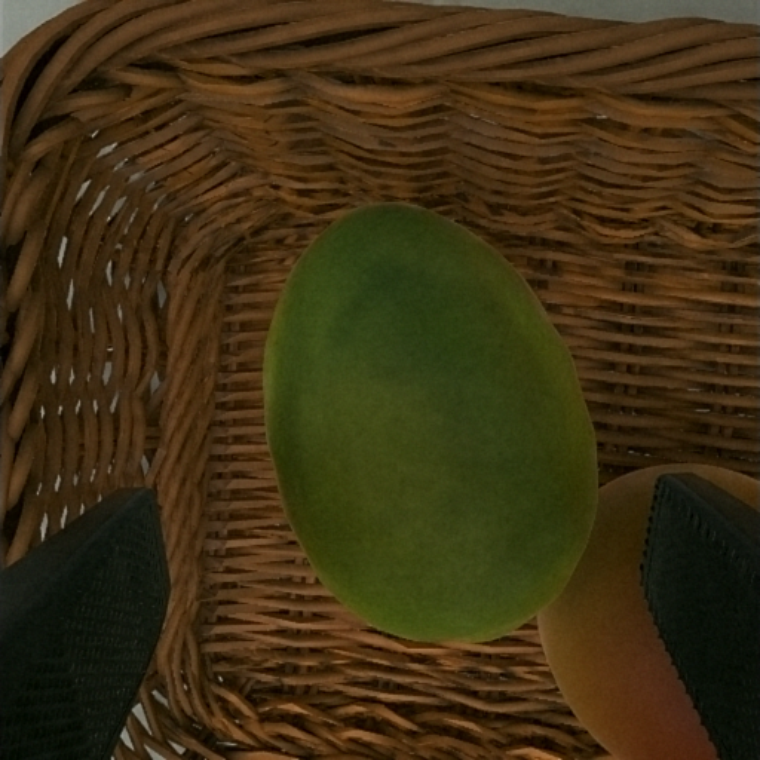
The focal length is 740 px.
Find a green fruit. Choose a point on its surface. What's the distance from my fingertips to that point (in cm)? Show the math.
Where the fingertips would meet: at (404, 525), depth ≈ 12.0 cm
Green fruit: at (474, 500), depth ≈ 11.1 cm
Ahead = object depth - fingertip depth = 11.1 - 12.0 = -0.9 cm
Right of the fingertips ≈ 1.0 cm
Down from the fingertips ≈ -0.5 cm
Straight-line distance = sqrt(ahead^2 + right^2 + down^2) = sqrt((-0.9)^2 + 1.0^2 + (-0.5)^2) = 1.4 cm
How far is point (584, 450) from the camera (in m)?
0.12
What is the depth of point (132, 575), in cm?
10.7
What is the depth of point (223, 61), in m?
0.13
